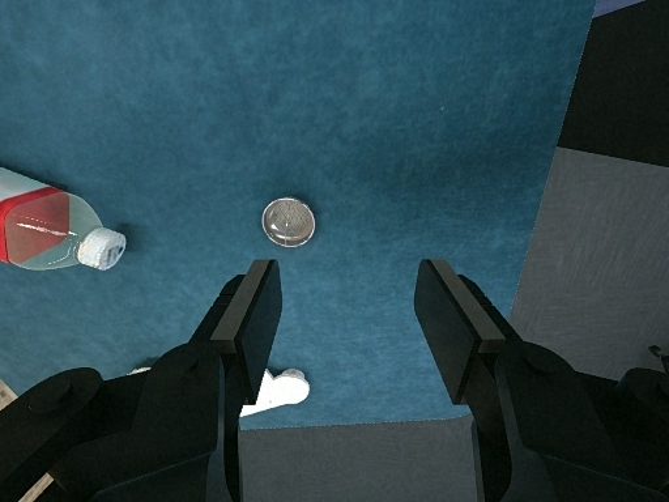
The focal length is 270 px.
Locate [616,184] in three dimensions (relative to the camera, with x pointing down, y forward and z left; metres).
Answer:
(-0.244, 1.002, -1.042)

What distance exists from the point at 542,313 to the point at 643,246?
18.07 inches

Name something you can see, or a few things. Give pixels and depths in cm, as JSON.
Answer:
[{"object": "silver disc", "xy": [294, 221], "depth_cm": 27.6}]

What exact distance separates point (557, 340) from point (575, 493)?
1.801 meters

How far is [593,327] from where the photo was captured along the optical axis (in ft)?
4.386

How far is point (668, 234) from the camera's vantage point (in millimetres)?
1097

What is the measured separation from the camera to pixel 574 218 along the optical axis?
3.497ft

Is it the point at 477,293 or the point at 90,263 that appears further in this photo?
the point at 90,263

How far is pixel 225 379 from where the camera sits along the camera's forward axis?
0.172 ft

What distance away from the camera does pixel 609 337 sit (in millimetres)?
1370

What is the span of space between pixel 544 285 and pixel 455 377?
1478 millimetres

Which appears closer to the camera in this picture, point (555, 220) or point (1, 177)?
point (1, 177)

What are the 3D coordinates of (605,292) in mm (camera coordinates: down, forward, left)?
(188, 1234, -1237)

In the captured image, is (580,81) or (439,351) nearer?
(439,351)

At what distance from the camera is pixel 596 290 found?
4.039ft

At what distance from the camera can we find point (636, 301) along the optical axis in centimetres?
125.9

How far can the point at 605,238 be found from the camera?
3.628 feet

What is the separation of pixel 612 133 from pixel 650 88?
4.9cm
